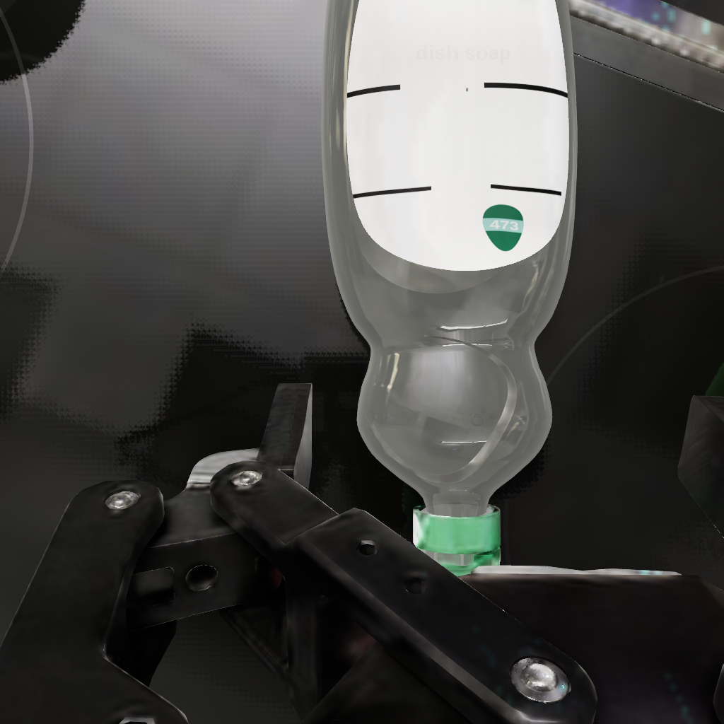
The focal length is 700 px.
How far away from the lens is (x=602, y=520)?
0.890ft

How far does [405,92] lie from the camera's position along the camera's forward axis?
0.221m

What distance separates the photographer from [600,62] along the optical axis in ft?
0.903

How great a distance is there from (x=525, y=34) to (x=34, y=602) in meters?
0.214

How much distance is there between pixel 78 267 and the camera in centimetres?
27.2

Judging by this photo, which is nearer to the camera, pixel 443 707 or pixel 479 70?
pixel 443 707

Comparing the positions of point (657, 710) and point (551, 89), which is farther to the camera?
point (551, 89)

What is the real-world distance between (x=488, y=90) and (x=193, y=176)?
0.390 feet

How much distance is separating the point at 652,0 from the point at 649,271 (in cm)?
11.1

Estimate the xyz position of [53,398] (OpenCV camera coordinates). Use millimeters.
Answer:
(-120, 14, 271)

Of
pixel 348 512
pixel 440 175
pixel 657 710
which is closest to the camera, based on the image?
pixel 657 710

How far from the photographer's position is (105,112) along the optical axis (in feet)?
0.896

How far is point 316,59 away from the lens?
0.900 feet

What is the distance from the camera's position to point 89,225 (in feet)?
0.893

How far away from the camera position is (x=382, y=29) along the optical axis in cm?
22.3

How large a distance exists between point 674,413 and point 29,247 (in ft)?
0.854

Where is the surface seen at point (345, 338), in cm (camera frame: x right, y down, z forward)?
(-0.6, -0.9, 27.2)
